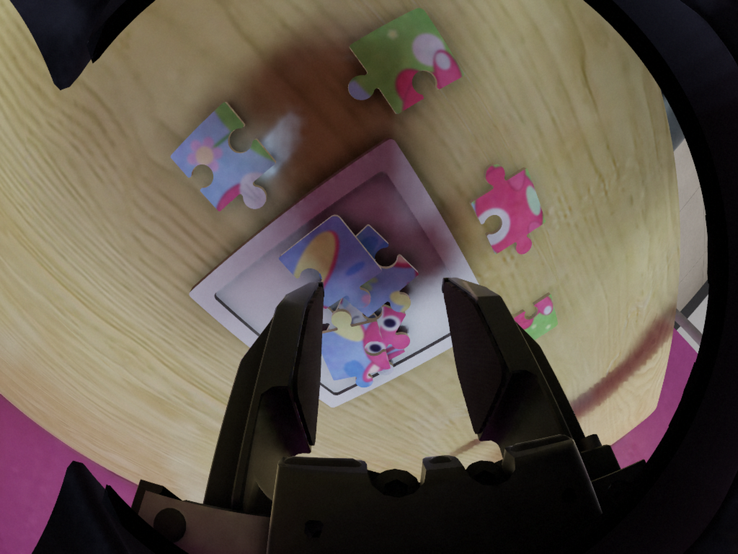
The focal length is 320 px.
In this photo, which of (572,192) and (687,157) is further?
(687,157)

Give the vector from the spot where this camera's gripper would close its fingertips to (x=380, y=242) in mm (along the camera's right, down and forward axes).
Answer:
(-1, -18, 16)

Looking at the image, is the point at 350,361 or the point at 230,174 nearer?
the point at 230,174

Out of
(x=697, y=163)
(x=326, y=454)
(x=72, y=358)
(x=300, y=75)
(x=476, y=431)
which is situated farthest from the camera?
(x=326, y=454)

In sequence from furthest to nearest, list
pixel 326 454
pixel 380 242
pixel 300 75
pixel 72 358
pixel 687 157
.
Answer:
pixel 687 157 → pixel 326 454 → pixel 72 358 → pixel 380 242 → pixel 300 75

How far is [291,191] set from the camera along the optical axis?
117 mm

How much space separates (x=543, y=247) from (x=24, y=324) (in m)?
0.33

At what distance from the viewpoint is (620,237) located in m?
0.15

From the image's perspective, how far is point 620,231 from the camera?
14.6 cm

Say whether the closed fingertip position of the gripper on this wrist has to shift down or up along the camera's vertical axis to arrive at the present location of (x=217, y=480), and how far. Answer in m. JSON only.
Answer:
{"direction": "down", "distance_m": 0.032}

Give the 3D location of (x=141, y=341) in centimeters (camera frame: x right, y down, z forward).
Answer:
(-12.9, 3.6, 14.7)

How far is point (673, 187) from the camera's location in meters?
0.13

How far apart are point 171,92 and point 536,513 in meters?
0.14

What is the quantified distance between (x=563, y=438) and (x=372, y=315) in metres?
0.12

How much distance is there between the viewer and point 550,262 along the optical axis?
15.0 cm

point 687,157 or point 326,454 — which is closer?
point 326,454

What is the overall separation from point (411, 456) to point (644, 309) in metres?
0.23

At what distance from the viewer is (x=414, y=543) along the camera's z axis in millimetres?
21

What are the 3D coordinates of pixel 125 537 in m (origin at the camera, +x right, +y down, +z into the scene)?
(-0.012, 0.012, 0.008)

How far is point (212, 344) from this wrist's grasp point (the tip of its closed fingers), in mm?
103

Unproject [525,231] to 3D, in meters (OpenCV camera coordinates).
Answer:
(0.072, -0.021, 0.135)

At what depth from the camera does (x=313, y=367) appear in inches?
3.09

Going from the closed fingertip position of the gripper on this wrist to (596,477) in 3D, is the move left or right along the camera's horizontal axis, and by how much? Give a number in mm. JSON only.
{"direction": "right", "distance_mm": 31}

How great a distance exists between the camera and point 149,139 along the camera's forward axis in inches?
3.76

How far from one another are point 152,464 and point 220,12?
14.27 inches

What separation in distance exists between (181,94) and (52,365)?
0.22m

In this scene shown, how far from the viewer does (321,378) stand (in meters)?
0.17
